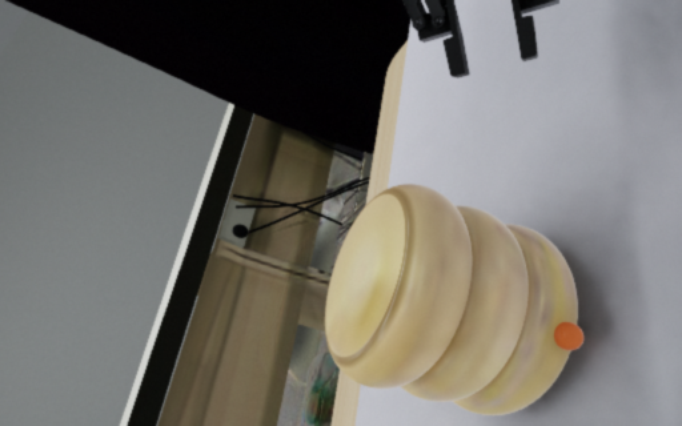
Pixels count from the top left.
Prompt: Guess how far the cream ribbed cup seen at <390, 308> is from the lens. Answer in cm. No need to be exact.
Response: approximately 22 cm

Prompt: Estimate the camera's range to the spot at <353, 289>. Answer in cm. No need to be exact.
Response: approximately 26 cm

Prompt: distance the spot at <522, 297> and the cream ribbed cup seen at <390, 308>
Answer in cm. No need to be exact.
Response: approximately 6 cm

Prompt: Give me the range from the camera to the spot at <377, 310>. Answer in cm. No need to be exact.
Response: approximately 23 cm

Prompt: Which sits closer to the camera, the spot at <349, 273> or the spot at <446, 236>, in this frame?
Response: the spot at <446, 236>

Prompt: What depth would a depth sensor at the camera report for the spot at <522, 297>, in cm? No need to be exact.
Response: approximately 23 cm

